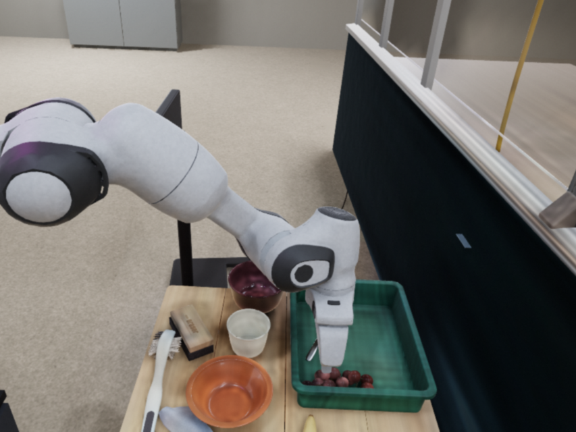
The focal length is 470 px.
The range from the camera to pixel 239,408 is 0.901 m.
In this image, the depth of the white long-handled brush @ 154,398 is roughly 0.890 m.
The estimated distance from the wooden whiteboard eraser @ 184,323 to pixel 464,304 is 0.722 m.
